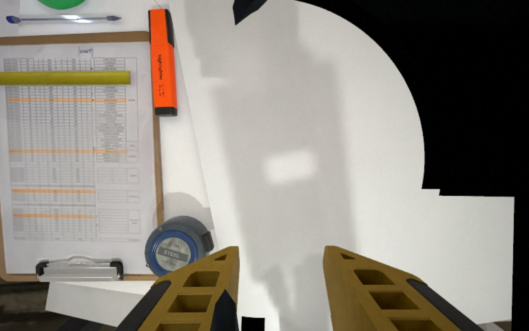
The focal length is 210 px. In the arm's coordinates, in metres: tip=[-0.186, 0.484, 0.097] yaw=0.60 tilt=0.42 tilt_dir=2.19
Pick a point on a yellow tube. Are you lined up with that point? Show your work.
Yellow tube: at (96, 75)
Going straight down, the gripper lands at: (272, 194)
Error right in the picture ~ -0.219 m
Error up in the picture ~ 0.145 m
Picture right, in the arm's axes = (cos(yaw), sin(yaw)) = (cos(0.60), sin(0.60)) = (0.825, 0.565)
Picture up, in the arm's axes = (-sin(yaw), cos(yaw)) = (-0.565, 0.825)
Move = error right * picture right + error up * picture up = -0.219 * (0.825, 0.565) + 0.145 * (-0.565, 0.825) = (-0.263, -0.004) m
Target = tip + move = (-0.186, 0.484) + (-0.263, -0.004) = (-0.449, 0.480) m
Length of the move = sqrt((-0.263)**2 + (-0.004)**2) = 0.263 m
Lined up (within 0.02 m)? 0.263 >= 0.02, so no
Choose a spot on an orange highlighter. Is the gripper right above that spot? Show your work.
Orange highlighter: at (166, 61)
Going straight down, the gripper lands at: (272, 194)
Error right in the picture ~ -0.127 m
Error up in the picture ~ 0.158 m
Picture right, in the arm's axes = (cos(yaw), sin(yaw)) = (cos(0.60), sin(0.60)) = (0.825, 0.565)
Picture up, in the arm's axes = (-sin(yaw), cos(yaw)) = (-0.565, 0.825)
Move = error right * picture right + error up * picture up = -0.127 * (0.825, 0.565) + 0.158 * (-0.565, 0.825) = (-0.194, 0.059) m
Target = tip + move = (-0.186, 0.484) + (-0.194, 0.059) = (-0.380, 0.543) m
Length of the move = sqrt((-0.194)**2 + 0.059**2) = 0.203 m
Lined up (within 0.02 m)? 0.203 >= 0.02, so no
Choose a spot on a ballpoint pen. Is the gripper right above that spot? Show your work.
Ballpoint pen: at (31, 18)
Going straight down, the gripper lands at: (272, 194)
Error right in the picture ~ -0.299 m
Error up in the picture ~ 0.215 m
Picture right, in the arm's axes = (cos(yaw), sin(yaw)) = (cos(0.60), sin(0.60)) = (0.825, 0.565)
Picture up, in the arm's axes = (-sin(yaw), cos(yaw)) = (-0.565, 0.825)
Move = error right * picture right + error up * picture up = -0.299 * (0.825, 0.565) + 0.215 * (-0.565, 0.825) = (-0.368, 0.008) m
Target = tip + move = (-0.186, 0.484) + (-0.368, 0.008) = (-0.554, 0.492) m
Length of the move = sqrt((-0.368)**2 + 0.008**2) = 0.368 m
Lined up (within 0.02 m)? 0.368 >= 0.02, so no
